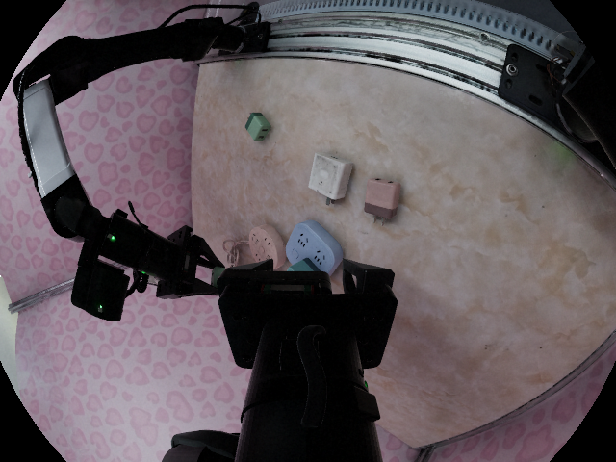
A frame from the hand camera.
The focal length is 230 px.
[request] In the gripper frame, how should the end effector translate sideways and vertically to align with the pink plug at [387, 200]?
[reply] 9.9 centimeters to the right and 5.0 centimeters up.
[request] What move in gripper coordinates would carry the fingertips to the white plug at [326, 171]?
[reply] 2.7 centimeters to the right, 7.9 centimeters up and 12.8 centimeters forward.
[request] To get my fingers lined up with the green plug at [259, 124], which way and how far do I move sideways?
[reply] 9.0 centimeters to the left.
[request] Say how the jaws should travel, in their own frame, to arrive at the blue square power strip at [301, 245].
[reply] 1.1 centimeters to the left, 5.1 centimeters down and 16.8 centimeters forward.
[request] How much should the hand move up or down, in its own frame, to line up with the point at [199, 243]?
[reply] 1.4 centimeters down.
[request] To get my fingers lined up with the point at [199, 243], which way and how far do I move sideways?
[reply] 15.6 centimeters to the left.
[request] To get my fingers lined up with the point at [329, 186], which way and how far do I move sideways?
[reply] 3.1 centimeters to the right.
